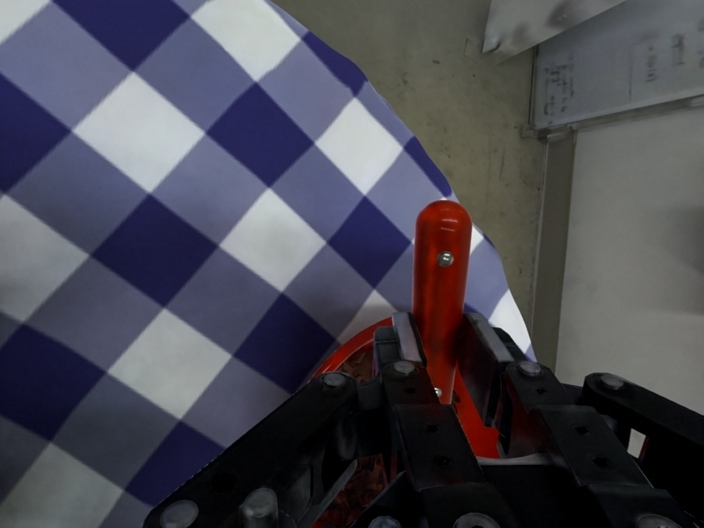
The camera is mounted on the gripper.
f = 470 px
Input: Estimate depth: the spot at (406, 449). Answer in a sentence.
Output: The picture puts the spot at (406, 449) at a depth of 0.086m.
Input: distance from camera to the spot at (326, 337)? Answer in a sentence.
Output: The spot at (326, 337) lies at roughly 0.286m from the camera.
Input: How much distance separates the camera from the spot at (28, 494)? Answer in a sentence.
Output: Along the camera's viewing axis, the spot at (28, 494) is 0.220m out.
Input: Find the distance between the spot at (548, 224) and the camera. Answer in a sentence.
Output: Measured from the camera, the spot at (548, 224) is 1.352m away.
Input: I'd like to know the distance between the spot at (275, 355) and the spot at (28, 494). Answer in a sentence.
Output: A straight line from the spot at (275, 355) to the spot at (28, 494) would be 0.130m long.
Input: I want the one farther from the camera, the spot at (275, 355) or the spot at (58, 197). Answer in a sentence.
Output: Between the spot at (275, 355) and the spot at (58, 197), the one lying at greater depth is the spot at (275, 355).
